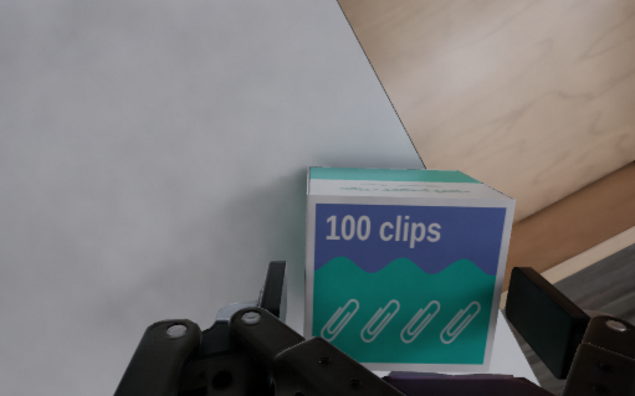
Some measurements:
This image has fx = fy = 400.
- distance from camera to pixel 205,135 (inches): 7.5
- which farther pixel 444,130 vs pixel 81,236: pixel 444,130
- measured depth of pixel 594,369 (inches): 3.4
- pixel 597,332 depth from viewpoint (inches): 4.2
- nearer item, pixel 414,343 vs pixel 480,138: pixel 414,343
- pixel 594,369 / pixel 480,138 distance (inches): 11.5
